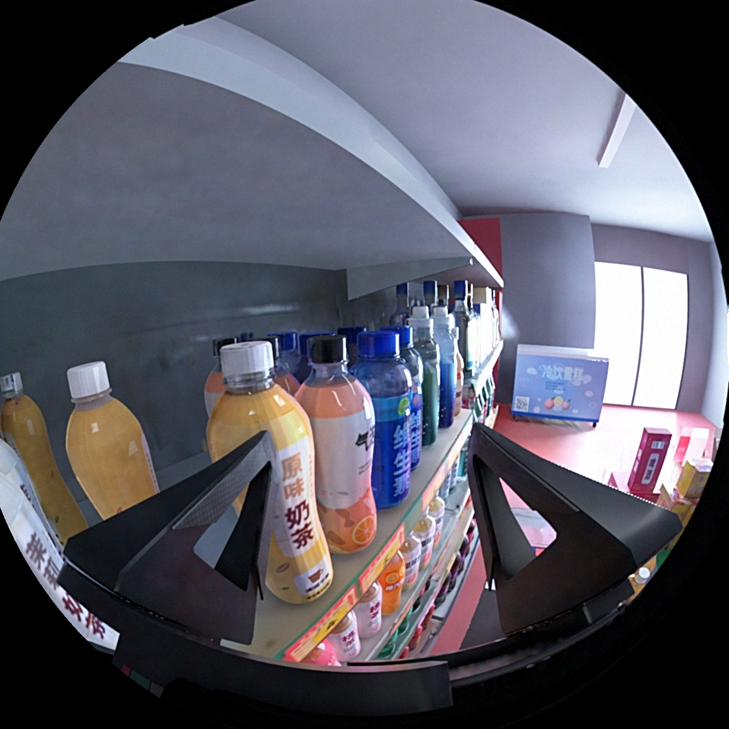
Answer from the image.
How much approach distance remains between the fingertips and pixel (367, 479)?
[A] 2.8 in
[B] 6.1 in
A
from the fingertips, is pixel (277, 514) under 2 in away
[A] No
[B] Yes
A
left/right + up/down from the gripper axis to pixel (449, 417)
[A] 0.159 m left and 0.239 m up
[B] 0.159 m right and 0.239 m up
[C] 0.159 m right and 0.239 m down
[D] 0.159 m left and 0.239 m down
C
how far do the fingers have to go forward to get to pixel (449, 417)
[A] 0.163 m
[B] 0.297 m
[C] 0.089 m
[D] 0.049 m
B
